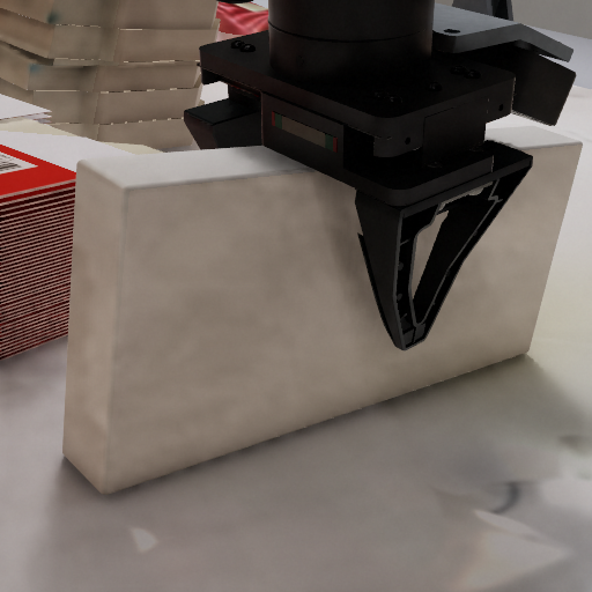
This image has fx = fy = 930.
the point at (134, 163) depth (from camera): 29 cm
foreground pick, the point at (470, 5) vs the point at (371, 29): The point at (371, 29)
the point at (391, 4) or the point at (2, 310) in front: The point at (391, 4)
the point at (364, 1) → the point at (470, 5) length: 10 cm
